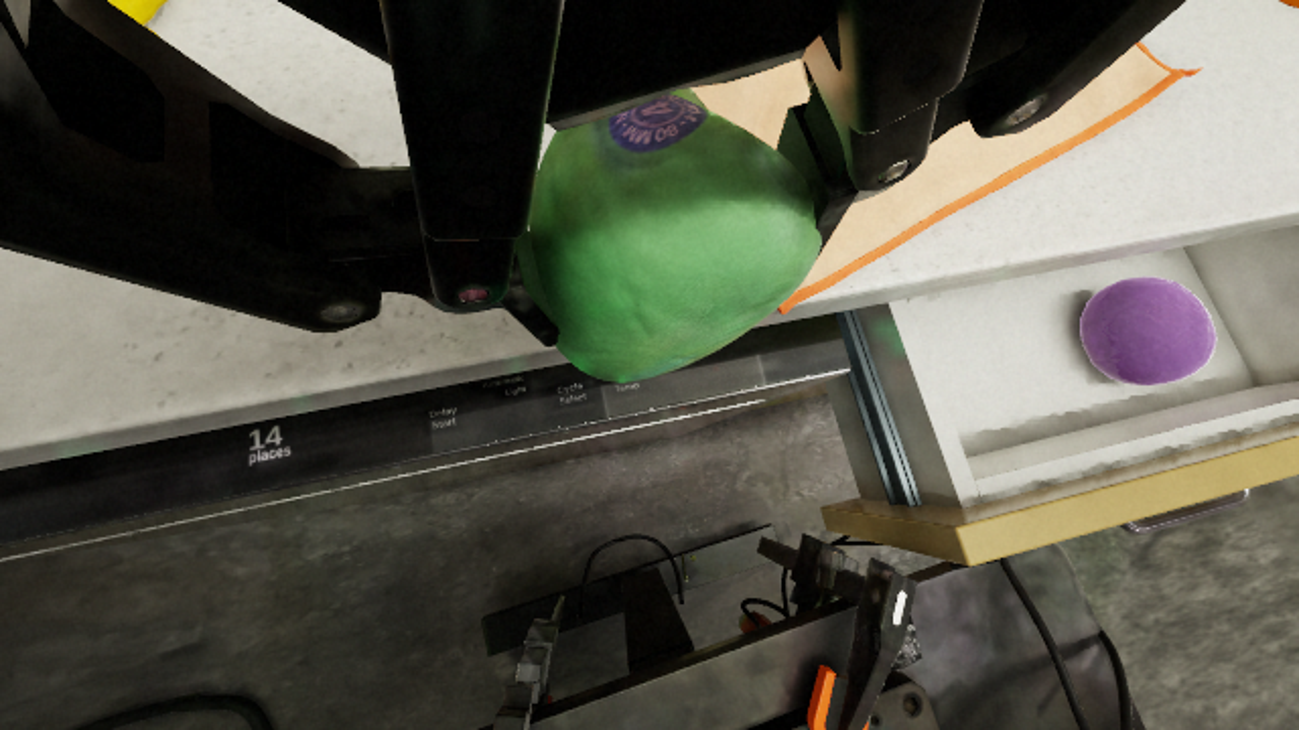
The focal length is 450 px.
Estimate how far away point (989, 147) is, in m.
0.23
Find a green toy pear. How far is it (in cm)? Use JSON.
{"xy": [697, 207], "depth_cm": 8.1}
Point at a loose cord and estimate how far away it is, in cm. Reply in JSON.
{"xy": [1046, 639], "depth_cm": 26.8}
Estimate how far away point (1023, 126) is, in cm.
7.3
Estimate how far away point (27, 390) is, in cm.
16.8
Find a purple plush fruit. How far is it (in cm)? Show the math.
Pixel: (1149, 331)
Edge pixels: (1148, 275), (1148, 384)
Size in pixels = 384 - 275 = 109 px
True size ≈ 8.6 cm
Depth = focal length × true size / size in pixels = 450 × 8.6 / 109 = 35.5 cm
